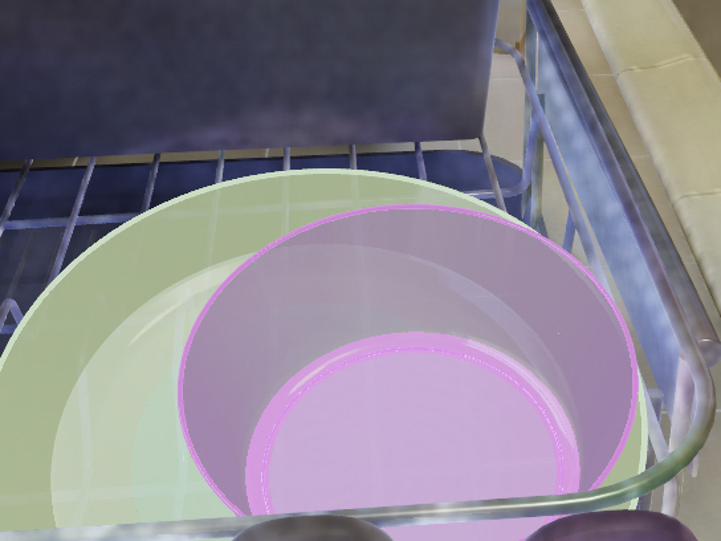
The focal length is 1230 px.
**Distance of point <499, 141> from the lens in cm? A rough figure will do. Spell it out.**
sixty-nine centimetres

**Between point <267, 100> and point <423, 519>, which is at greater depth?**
point <267, 100>

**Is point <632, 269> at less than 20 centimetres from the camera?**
no

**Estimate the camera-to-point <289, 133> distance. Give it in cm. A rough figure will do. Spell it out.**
fifty-six centimetres

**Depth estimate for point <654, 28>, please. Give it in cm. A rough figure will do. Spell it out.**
seventy-nine centimetres

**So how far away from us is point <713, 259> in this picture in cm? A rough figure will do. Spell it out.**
fifty-seven centimetres

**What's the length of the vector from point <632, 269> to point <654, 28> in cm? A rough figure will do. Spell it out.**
forty-four centimetres

